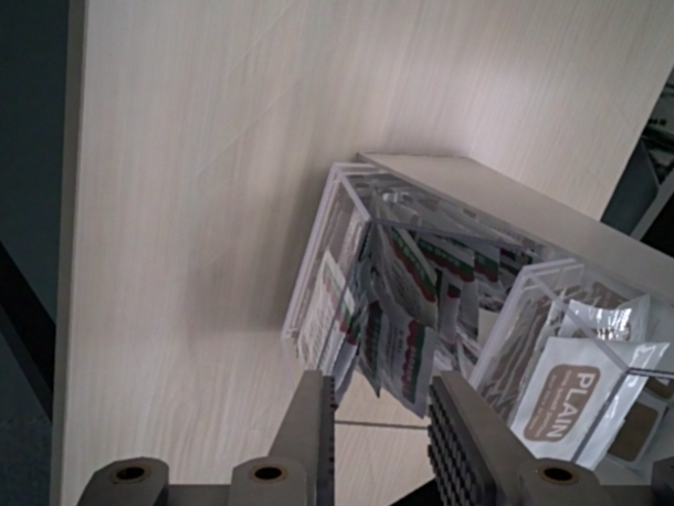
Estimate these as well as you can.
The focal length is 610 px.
- Guess how far the white storage rack at (579, 229) is from the lens. Use m.
- 0.360 meters.
- Looking at this photo, what's the depth of the point at (644, 252)? Use m.
- Its depth is about 0.355 meters.
- Can you tell how far the point at (97, 477) is from the camera? Use m.
- Maybe 0.088 meters.
- i need the depth for the white sachet at (338, 331)
Use m.
- It's roughly 0.296 meters from the lens.
- How far away does the container at (349, 190) sit from the point where this was shot? Use m.
- That's 0.313 meters.
